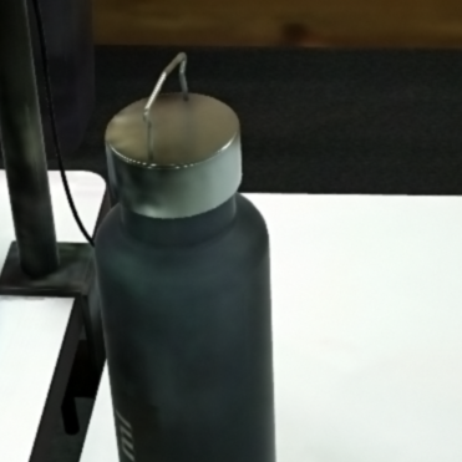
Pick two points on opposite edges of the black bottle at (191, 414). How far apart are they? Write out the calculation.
Real span ≈ 6.9 cm
Edges: (114, 422), (273, 407)
Span in pixels = √((273 - 114)² + (422 - 407)²) = 160 px
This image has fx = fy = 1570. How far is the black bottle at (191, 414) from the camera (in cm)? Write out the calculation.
Depth = focal length · real span / span in pixels = 1570 · 6.9 / 160 = 67.7 cm
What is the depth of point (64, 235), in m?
0.992
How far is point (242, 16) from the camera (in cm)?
253.2
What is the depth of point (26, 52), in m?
0.858
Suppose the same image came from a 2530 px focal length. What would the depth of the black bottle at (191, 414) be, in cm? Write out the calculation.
Depth = focal length · real span / span in pixels = 2530 · 6.9 / 160 = 109.1 cm
